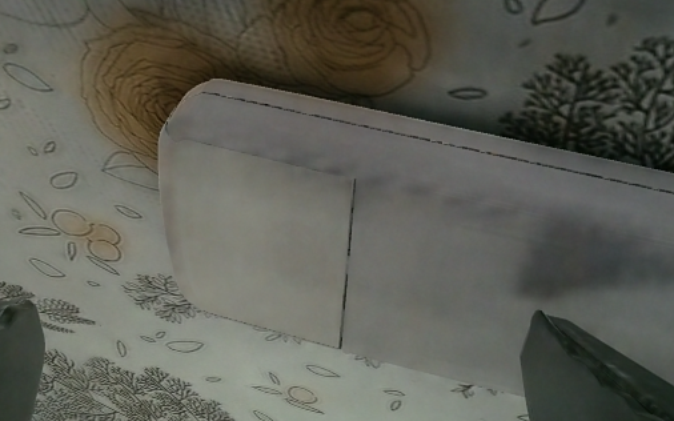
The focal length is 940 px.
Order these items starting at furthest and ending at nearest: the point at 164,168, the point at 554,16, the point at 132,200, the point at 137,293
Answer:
the point at 137,293 > the point at 132,200 > the point at 164,168 > the point at 554,16

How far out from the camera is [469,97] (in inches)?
6.12

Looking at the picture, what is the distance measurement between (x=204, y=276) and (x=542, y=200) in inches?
2.71

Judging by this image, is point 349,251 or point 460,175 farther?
point 349,251

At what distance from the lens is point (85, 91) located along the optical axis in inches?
7.07

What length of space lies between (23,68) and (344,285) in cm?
7.4

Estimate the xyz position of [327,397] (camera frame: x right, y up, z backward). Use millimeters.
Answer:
(-3, -47, -236)

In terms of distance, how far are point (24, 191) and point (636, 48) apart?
0.134m

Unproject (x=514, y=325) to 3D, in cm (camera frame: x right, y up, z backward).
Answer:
(3.1, -2.0, -16.6)

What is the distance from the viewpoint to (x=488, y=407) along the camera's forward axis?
0.719 feet

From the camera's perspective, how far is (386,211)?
153 millimetres

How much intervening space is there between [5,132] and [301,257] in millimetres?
72

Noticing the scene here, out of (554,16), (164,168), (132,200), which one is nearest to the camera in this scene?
(554,16)

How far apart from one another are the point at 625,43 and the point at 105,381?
0.178m

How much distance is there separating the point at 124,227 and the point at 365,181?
0.078 m

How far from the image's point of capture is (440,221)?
0.152 meters

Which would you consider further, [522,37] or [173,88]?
[173,88]

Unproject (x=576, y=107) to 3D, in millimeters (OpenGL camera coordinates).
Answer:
(38, 16, -151)

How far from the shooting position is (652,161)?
0.508 ft

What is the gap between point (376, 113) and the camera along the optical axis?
6.14 inches

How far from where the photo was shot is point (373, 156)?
149 mm

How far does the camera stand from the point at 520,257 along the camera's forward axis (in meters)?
0.153

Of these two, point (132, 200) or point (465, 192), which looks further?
point (132, 200)
